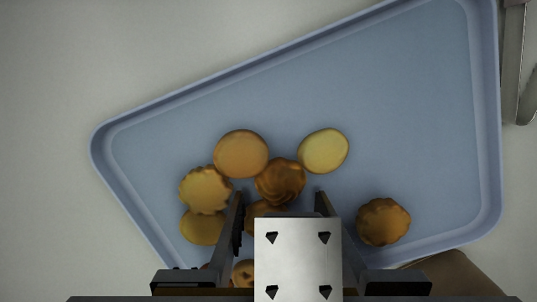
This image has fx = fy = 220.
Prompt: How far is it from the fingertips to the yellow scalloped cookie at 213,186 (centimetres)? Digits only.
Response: 5.5

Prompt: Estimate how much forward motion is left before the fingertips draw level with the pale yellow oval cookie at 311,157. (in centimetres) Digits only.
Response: 1.4

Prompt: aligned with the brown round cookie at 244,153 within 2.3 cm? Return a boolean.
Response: false

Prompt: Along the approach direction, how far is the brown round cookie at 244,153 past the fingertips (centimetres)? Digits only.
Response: 0.9

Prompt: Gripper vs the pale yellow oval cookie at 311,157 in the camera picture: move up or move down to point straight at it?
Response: up

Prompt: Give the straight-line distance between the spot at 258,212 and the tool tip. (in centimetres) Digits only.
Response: 2.8

